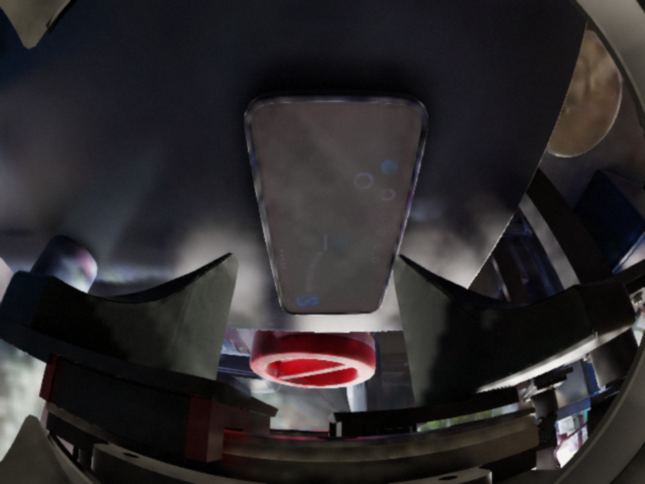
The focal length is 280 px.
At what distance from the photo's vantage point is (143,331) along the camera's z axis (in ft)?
0.216

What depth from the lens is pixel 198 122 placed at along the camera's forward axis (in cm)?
11.5

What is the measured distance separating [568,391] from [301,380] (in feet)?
3.791

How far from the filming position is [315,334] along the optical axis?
11.90 inches

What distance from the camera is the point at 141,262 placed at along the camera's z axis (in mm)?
189

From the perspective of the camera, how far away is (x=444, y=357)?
85 millimetres

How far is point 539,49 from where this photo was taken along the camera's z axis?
8.1 centimetres

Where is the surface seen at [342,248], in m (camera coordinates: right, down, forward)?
(0.011, 0.004, 0.164)

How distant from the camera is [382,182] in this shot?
5.12 inches

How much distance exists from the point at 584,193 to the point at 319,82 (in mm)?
1697

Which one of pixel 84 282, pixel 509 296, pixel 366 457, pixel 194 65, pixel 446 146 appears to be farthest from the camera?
pixel 509 296

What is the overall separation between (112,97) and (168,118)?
3.5 centimetres

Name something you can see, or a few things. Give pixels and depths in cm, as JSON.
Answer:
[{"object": "dark grey smartphone", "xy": [359, 142], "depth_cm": 11.5}]

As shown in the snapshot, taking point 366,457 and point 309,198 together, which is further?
point 309,198

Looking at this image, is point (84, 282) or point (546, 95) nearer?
point (546, 95)

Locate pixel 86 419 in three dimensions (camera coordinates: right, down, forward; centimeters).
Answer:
(-3.2, 2.4, 2.3)

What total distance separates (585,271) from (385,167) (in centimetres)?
31.3

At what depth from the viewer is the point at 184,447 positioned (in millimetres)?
23
